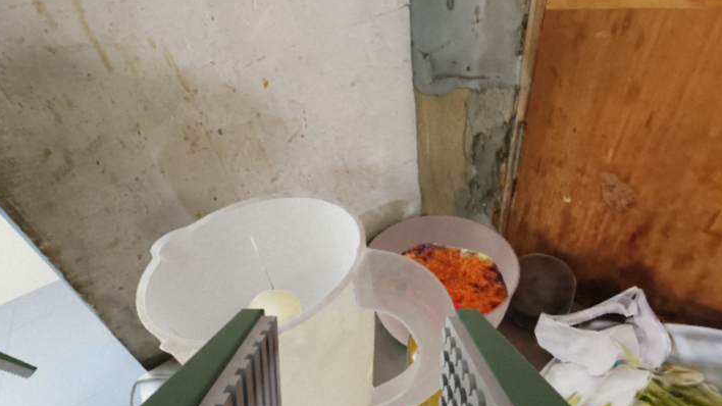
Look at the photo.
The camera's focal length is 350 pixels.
1. Horizontally speaking, is the point at [144, 300] right of the tool tip?
No.
2. If the gripper moves 17 cm in the direction it points, is it still short of the point at [144, 300], or not?
No.
